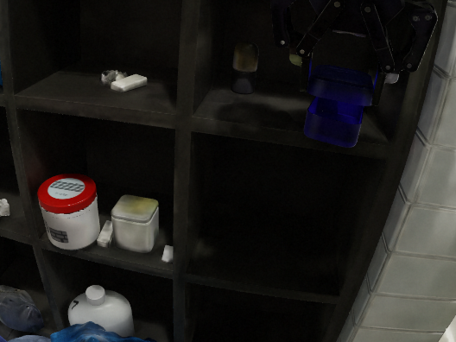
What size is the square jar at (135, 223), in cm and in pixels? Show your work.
True span ≈ 8.8 cm
Endpoints: (135, 196), (135, 251)
Span in pixels = 251 - 196 = 55 px
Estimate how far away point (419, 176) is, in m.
0.403
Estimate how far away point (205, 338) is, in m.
0.779
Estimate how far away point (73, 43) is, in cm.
61.1
